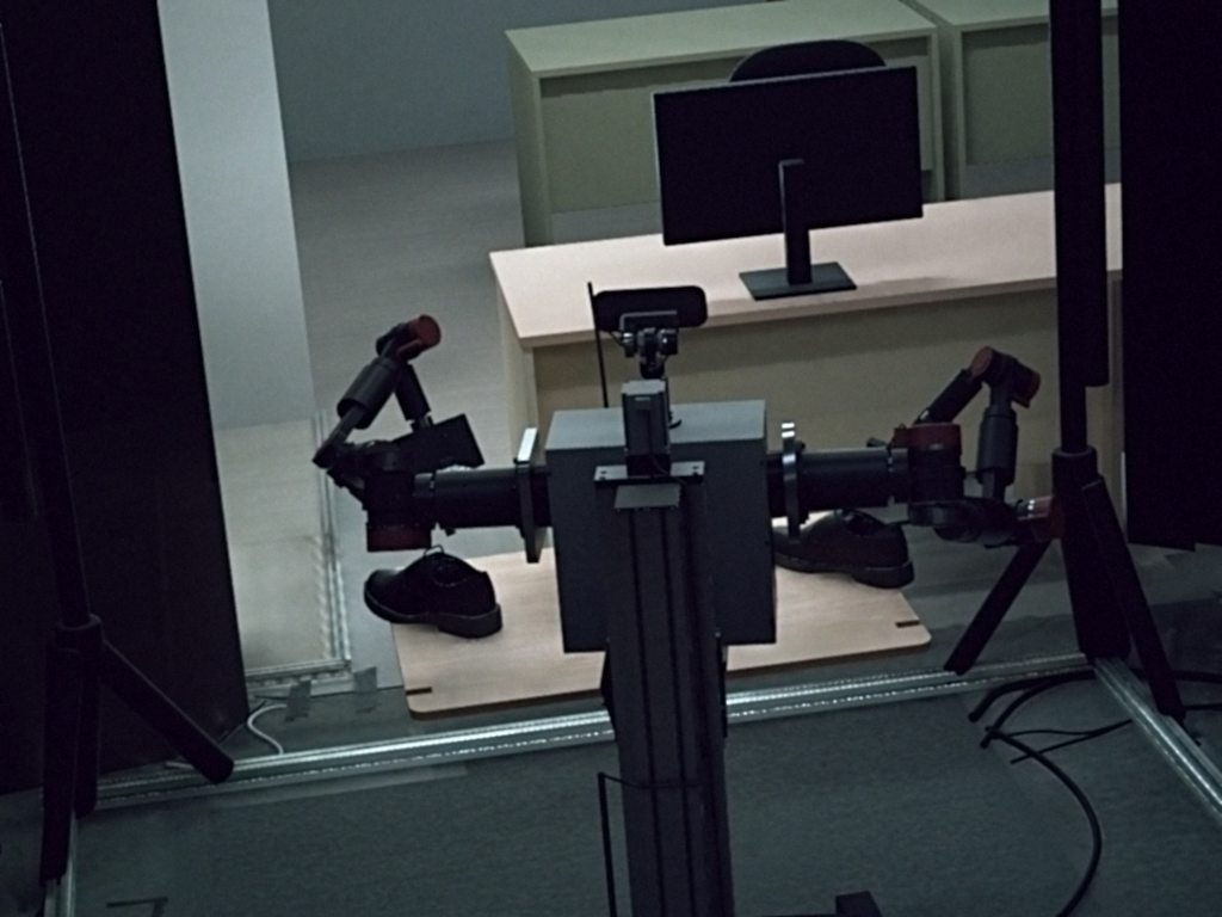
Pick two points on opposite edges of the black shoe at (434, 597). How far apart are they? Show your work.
Physical size: about 11.6 cm
Edge pixels: (429, 624), (444, 552)
Size in pixels = sqrt((444 - 429)^2 + (624 - 552)^2) = 74 px
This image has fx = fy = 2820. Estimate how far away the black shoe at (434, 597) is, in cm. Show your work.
Depth = focal length * physical size / size in pixels = 2820 * 11.6 / 74 = 442.1 cm
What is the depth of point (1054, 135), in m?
5.310
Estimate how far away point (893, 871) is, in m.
5.088
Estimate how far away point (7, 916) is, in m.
5.192
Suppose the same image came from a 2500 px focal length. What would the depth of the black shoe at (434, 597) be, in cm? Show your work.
Depth = focal length * physical size / size in pixels = 2500 * 11.6 / 74 = 391.9 cm
